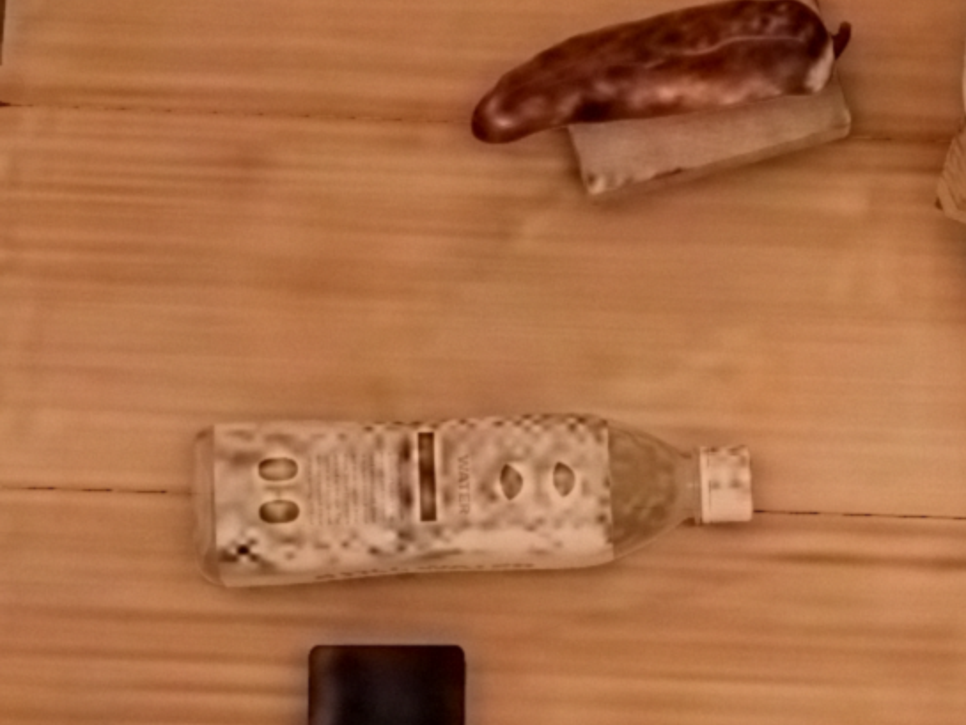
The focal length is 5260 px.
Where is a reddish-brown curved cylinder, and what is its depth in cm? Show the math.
Pixel: (692, 80)
Endpoints: (487, 91), (850, 34)
Apparent size = √((850 - 487)² + (91 - 34)²) = 367 px
True size ≈ 14.2 cm
Distance from the camera = focal length · true size / apparent size = 5260 · 14.2 / 367 = 203.5 cm
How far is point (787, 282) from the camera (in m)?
2.07
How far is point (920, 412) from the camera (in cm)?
206.3
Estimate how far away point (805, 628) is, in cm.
204.6
